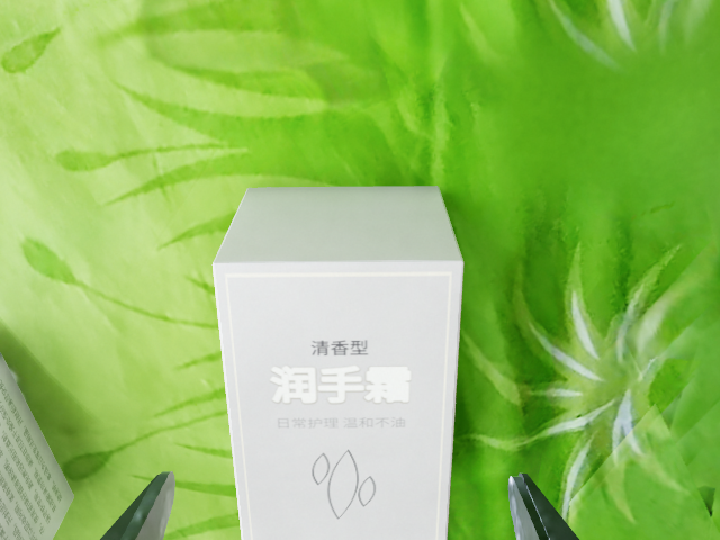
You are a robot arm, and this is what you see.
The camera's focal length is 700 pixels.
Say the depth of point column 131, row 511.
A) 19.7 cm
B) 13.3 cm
B)
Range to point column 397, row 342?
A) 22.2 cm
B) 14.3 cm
B)
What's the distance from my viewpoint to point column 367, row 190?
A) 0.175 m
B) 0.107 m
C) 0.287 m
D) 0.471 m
A)
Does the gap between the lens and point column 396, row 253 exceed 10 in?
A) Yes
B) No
B)
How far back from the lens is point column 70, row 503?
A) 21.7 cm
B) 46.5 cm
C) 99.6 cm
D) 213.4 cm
A)
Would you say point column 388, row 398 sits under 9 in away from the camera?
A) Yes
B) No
A)
